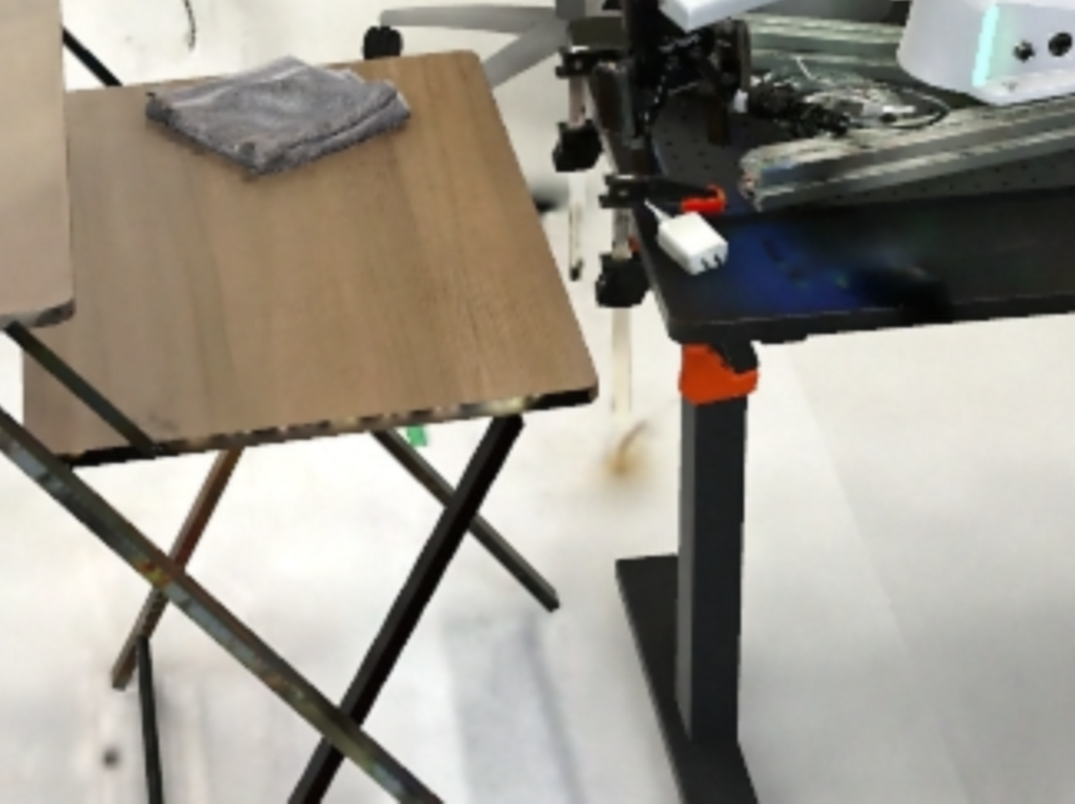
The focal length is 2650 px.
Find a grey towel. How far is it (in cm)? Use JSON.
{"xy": [266, 134], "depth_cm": 240.7}
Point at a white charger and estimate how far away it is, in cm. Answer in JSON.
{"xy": [686, 229], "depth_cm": 221.7}
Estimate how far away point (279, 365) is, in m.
2.112
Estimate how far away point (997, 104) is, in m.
2.330
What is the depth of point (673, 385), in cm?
336.6
